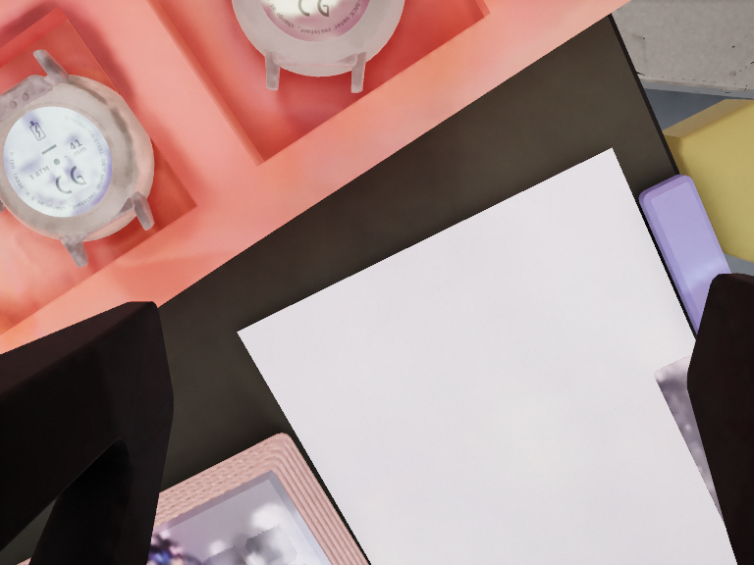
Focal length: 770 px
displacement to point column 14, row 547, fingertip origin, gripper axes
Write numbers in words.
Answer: fifteen centimetres to the left, then twenty-one centimetres down, then fifteen centimetres forward
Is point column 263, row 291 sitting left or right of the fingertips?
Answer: left
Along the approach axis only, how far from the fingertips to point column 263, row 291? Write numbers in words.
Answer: eighteen centimetres
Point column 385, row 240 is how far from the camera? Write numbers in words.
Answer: twenty-eight centimetres
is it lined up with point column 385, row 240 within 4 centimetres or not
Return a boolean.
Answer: false
